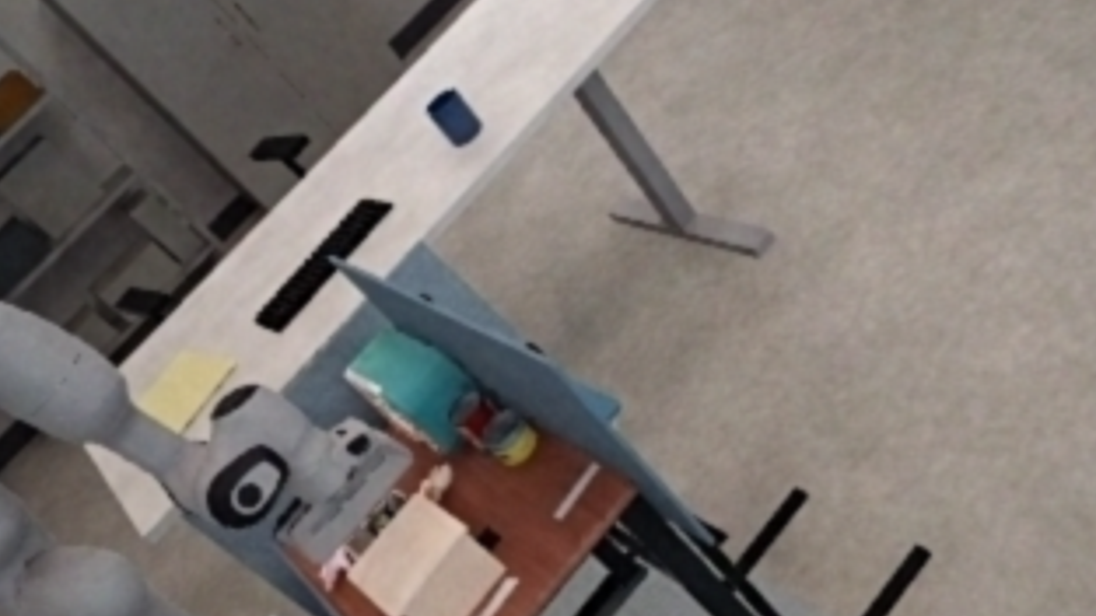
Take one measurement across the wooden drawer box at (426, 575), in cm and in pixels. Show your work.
Real size ≈ 16.8 cm
Edge pixels: (378, 536), (470, 612)
Size in the image = √((470 - 378)² + (612 - 536)²) = 119 px
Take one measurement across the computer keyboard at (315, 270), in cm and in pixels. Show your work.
Real size ≈ 36.0 cm
Edge pixels: (264, 328), (380, 199)
Size in the image = √((380 - 264)² + (328 - 199)²) = 173 px
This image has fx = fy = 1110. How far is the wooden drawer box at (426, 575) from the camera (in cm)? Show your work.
Depth = focal length · real size / size in the image = 1110 · 16.8 / 119 = 156.7 cm
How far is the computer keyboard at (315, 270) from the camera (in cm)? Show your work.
Depth = focal length · real size / size in the image = 1110 · 36.0 / 173 = 231.0 cm
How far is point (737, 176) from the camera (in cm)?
304.0
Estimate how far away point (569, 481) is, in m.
1.541
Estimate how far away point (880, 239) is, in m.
2.546
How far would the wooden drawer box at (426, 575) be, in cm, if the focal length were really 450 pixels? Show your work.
Depth = focal length · real size / size in the image = 450 · 16.8 / 119 = 63.5 cm
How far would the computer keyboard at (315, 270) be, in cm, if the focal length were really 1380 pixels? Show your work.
Depth = focal length · real size / size in the image = 1380 · 36.0 / 173 = 287.2 cm
